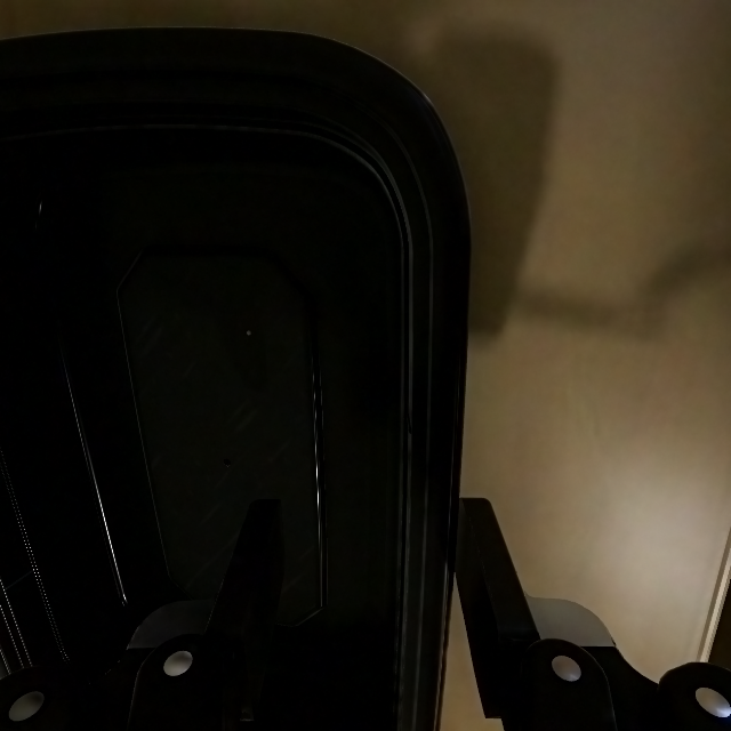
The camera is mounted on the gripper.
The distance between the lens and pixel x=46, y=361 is 16 centimetres.
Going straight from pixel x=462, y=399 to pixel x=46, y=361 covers 14 centimetres.
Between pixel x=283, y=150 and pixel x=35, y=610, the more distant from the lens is pixel x=35, y=610.
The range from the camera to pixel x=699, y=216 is 11 centimetres.
